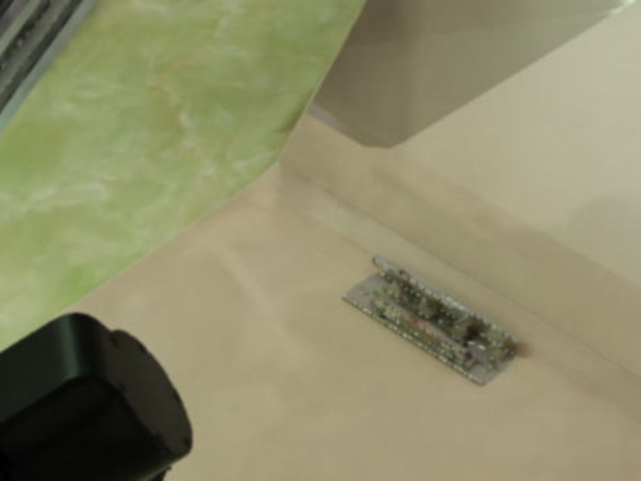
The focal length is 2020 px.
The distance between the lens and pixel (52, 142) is 47.2 in.
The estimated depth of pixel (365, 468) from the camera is 39.3 in.
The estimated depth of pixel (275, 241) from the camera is 44.3 in.
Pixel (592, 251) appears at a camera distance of 41.6 in.
